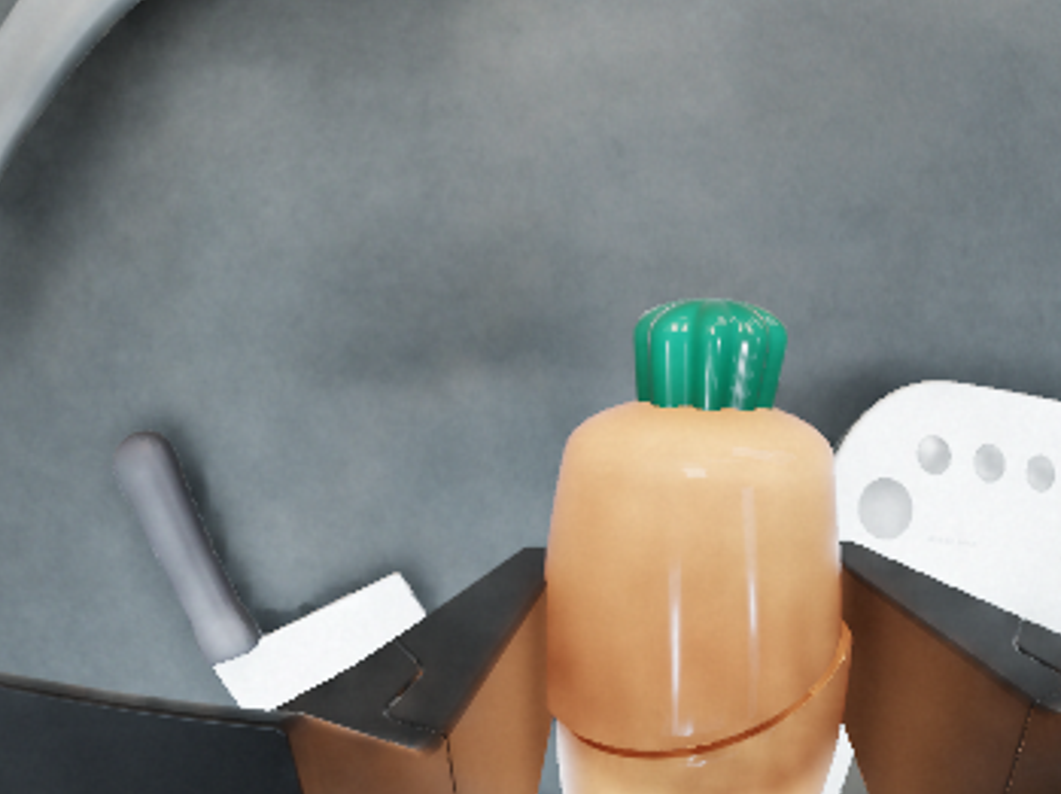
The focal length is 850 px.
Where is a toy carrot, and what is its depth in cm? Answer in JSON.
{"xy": [712, 582], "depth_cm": 7.9}
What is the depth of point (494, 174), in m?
0.18
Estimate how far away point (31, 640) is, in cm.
17.7
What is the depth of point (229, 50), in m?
0.17
